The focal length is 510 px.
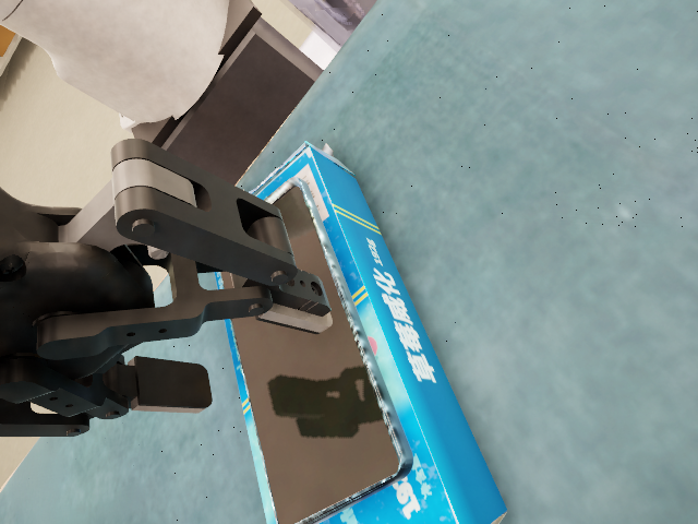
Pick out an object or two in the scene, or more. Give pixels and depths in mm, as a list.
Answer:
- blue box [442,488]: 200 mm

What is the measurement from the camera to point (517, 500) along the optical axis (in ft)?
0.74

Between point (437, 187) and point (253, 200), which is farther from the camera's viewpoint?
point (437, 187)

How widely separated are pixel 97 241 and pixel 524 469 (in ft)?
0.64

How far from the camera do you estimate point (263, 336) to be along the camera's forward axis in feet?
0.87

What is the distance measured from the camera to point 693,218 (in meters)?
0.21

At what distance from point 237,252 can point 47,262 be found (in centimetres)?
4.7

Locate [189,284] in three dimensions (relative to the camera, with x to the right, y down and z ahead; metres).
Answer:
(-0.051, 0.007, 0.163)

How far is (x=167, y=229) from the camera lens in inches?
5.05

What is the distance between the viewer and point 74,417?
20.8cm

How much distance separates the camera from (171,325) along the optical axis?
15.7cm

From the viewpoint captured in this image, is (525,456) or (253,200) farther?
(525,456)

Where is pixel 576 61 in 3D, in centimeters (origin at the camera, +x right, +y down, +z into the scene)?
(11.4, -10.0, 25.8)

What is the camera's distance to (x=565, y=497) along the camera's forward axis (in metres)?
0.21

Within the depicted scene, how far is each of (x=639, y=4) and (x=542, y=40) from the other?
4.5 cm

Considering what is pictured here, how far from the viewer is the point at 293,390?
245 mm

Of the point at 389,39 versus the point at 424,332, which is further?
the point at 389,39

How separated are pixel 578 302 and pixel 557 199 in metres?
0.05
